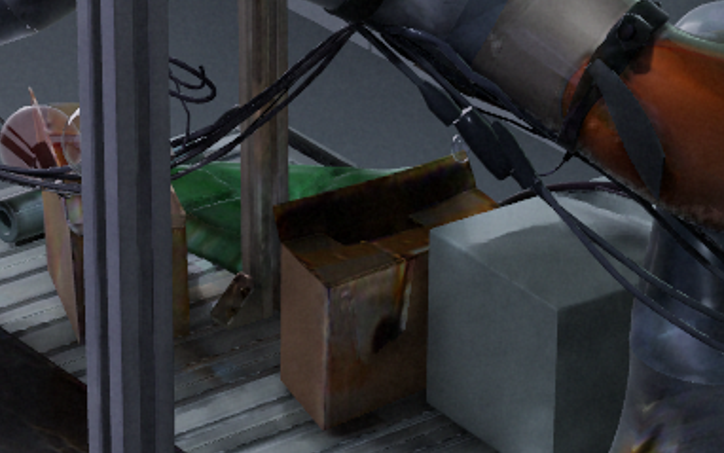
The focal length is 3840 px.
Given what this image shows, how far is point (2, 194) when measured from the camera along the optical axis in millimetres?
3464

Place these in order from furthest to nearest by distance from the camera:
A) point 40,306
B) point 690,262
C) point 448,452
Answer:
point 40,306 > point 448,452 > point 690,262

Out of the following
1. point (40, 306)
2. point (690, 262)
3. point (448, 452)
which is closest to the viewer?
point (690, 262)

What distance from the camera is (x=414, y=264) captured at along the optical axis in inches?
121.13

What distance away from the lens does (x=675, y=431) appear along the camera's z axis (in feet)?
9.20

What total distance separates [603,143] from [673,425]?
0.806ft

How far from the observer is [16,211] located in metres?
3.35

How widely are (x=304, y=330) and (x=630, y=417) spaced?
34.7 centimetres

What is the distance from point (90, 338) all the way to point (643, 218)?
1.34 m

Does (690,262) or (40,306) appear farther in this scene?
(40,306)

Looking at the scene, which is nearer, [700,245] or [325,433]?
[700,245]

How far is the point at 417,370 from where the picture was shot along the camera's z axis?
10.255 ft

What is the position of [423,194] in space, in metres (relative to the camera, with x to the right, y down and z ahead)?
(0.051, -0.026, 3.157)

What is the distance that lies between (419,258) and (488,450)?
16.4cm

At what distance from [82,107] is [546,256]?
1314 mm

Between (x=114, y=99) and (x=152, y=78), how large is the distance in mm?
20

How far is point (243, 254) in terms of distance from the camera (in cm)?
324.4

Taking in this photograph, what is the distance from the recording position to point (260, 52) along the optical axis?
3140mm

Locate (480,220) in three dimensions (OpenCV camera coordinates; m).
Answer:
(0.094, -0.005, 3.058)

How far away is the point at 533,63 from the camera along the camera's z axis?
2.69 metres

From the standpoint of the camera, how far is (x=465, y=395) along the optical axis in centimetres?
306.4

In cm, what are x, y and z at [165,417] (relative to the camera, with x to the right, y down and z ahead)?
(-9.1, 8.9, 178.1)
